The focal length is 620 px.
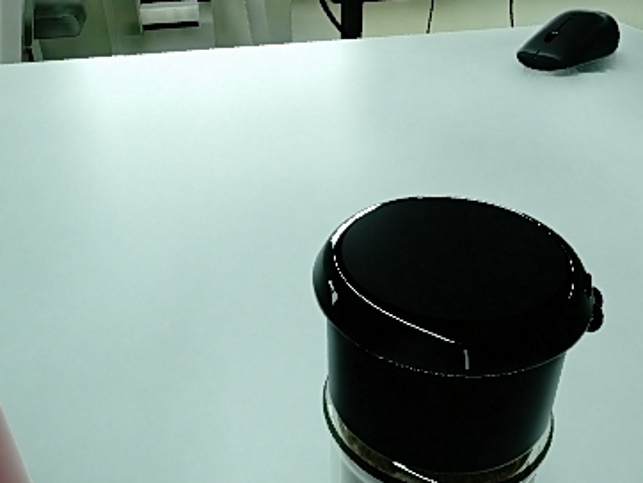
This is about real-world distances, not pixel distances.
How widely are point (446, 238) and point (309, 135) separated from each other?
322 mm

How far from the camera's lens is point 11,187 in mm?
354

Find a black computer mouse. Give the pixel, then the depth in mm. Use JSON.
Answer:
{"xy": [590, 27], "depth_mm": 506}

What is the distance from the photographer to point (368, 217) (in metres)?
0.101

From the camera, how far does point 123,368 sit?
228 millimetres

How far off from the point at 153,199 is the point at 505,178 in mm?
197

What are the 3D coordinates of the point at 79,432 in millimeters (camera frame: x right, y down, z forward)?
(-79, 62, 203)

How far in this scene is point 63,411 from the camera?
0.211 metres

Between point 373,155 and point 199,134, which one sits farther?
point 199,134

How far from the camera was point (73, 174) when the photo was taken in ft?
1.201

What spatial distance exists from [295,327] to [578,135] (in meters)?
0.256

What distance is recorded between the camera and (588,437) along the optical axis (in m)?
0.198

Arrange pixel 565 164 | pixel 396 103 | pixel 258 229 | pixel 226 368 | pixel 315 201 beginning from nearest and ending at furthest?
1. pixel 226 368
2. pixel 258 229
3. pixel 315 201
4. pixel 565 164
5. pixel 396 103

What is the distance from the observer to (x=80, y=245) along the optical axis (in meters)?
0.299

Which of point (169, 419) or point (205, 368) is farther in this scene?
point (205, 368)

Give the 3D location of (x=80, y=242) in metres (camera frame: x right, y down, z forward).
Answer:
(-0.118, 0.000, 0.302)

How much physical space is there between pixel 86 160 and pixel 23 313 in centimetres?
15.2

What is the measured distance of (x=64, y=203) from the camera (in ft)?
1.103
